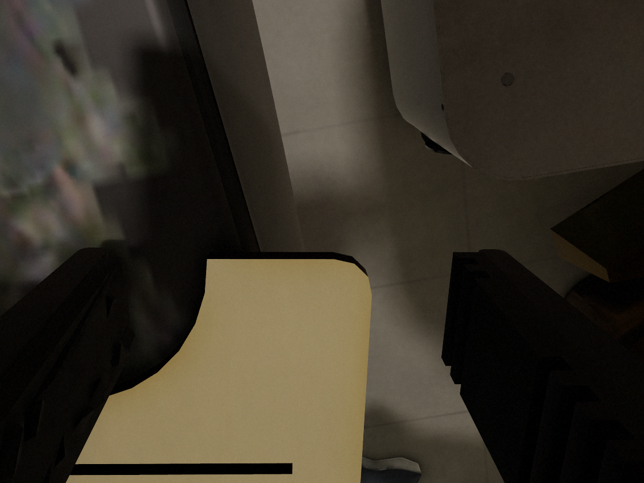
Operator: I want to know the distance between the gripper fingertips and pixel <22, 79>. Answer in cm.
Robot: 4.9
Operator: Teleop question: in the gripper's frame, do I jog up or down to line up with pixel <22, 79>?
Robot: up
